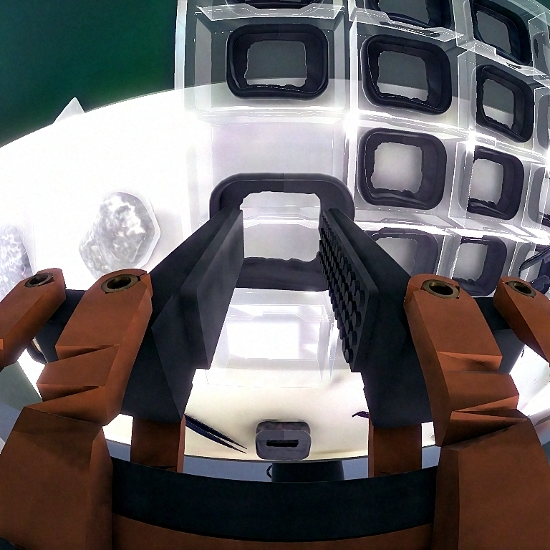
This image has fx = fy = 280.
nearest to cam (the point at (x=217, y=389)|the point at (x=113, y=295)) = point at (x=113, y=295)
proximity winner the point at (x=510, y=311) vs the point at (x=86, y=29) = point at (x=510, y=311)
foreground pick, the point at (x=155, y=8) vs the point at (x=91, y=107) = point at (x=155, y=8)
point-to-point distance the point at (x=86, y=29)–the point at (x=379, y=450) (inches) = 10
